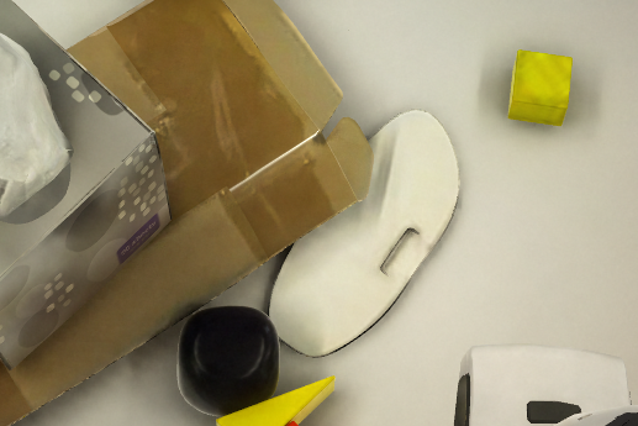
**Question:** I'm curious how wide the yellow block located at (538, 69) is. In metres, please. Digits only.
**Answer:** 0.033

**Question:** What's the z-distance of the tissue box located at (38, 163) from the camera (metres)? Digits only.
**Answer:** 1.039

